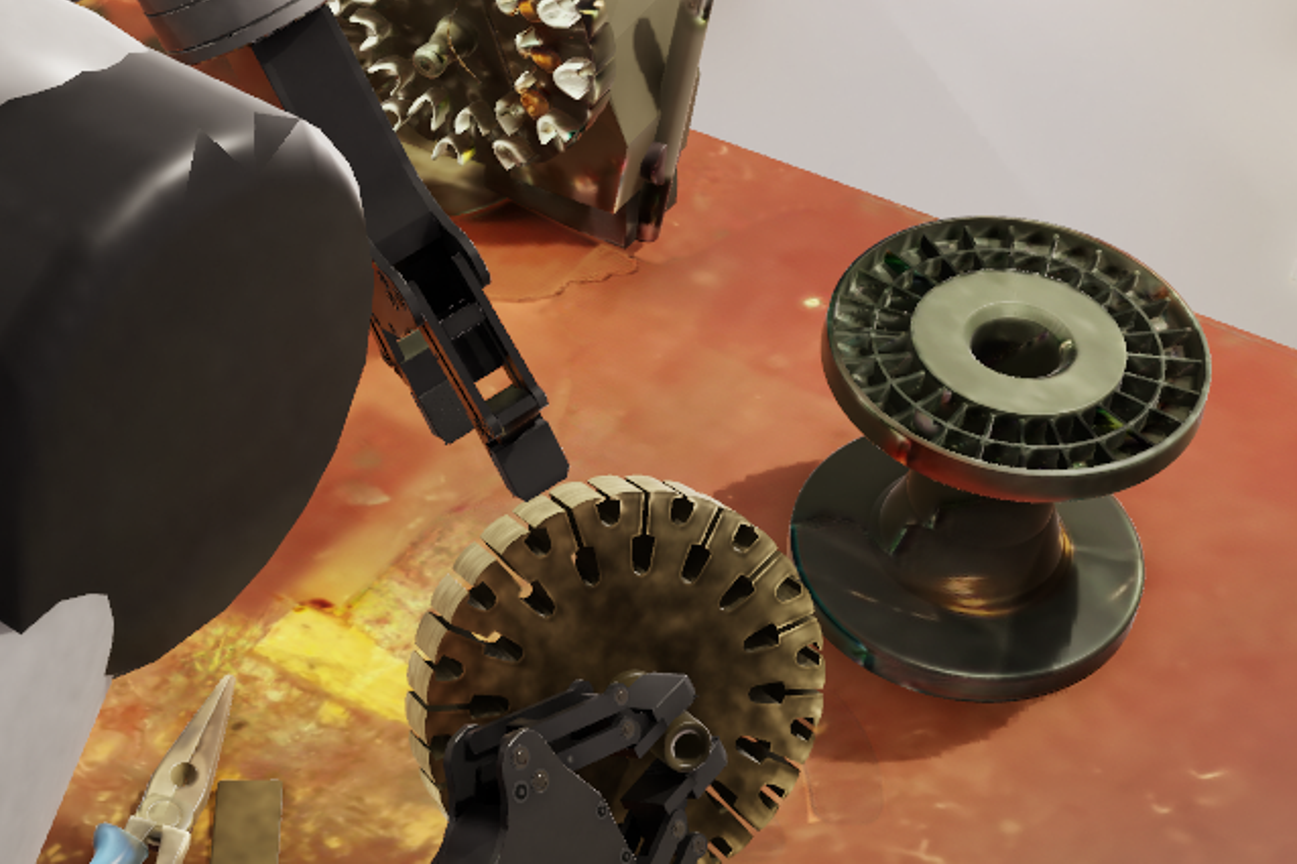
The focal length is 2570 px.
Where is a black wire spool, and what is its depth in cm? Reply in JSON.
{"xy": [962, 519], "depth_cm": 95.6}
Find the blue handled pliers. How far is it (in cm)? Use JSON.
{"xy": [181, 799], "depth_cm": 88.7}
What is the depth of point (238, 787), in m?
0.900
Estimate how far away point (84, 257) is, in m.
0.303
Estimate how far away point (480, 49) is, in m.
1.025
